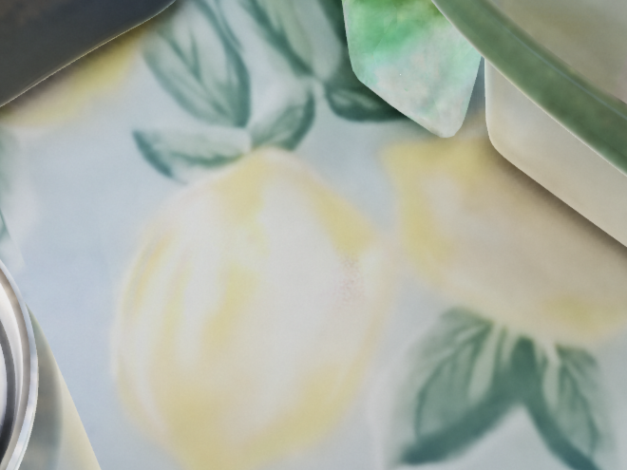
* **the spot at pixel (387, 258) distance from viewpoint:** 32.9cm
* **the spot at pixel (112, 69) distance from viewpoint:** 35.8cm
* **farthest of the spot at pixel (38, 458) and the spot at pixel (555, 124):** the spot at pixel (555, 124)
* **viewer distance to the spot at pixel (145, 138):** 34.7cm
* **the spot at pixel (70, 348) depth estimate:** 31.6cm
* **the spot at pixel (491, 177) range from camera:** 34.2cm
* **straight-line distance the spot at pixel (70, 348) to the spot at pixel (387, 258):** 8.4cm
